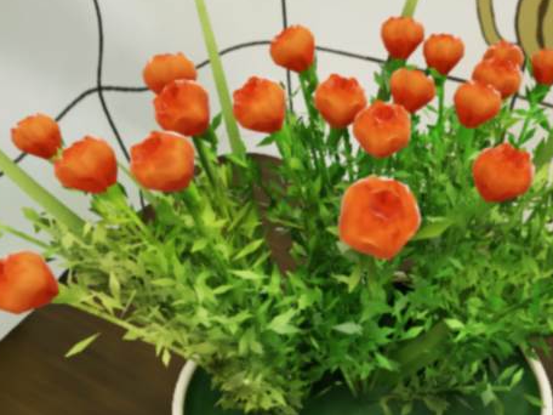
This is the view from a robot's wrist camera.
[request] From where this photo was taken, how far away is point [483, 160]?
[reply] about 7.0 centimeters
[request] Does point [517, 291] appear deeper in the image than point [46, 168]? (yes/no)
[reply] no
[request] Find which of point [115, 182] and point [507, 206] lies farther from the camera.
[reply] point [507, 206]
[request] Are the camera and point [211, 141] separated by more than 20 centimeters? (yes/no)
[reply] no
